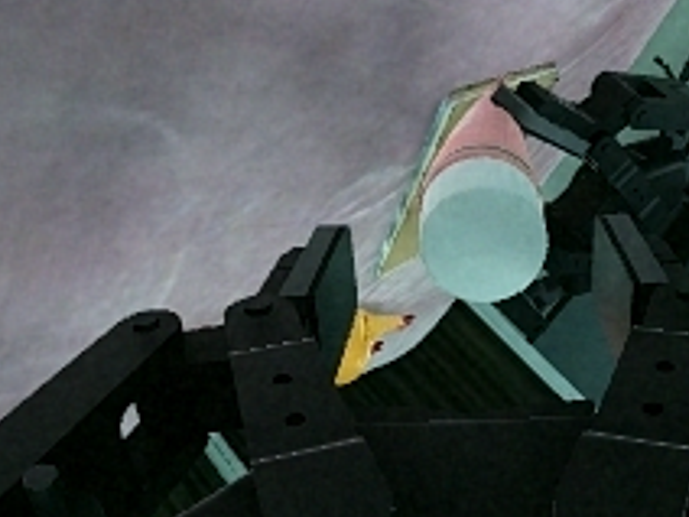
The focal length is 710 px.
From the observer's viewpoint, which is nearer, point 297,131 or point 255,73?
point 255,73

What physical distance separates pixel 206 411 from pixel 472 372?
1.05 meters

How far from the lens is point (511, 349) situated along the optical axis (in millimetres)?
1092

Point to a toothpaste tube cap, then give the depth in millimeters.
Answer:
(472, 251), 169 millimeters

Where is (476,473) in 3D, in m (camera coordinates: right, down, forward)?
(0.014, 0.025, 0.077)

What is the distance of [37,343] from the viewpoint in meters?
0.41

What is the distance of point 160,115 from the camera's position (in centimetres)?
34.0

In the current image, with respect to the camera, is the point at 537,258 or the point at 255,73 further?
the point at 255,73

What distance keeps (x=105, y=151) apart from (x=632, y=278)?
11.00 inches

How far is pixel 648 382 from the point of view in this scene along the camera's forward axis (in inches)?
3.05

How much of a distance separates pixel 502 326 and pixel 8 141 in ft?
3.01

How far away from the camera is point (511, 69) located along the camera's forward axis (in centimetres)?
55.1

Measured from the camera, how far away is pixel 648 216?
0.28m

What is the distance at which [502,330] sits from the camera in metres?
1.10

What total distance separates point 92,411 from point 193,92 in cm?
27.2

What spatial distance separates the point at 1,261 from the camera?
0.34m

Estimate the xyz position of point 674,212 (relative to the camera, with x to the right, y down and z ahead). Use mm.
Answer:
(150, -18, 298)
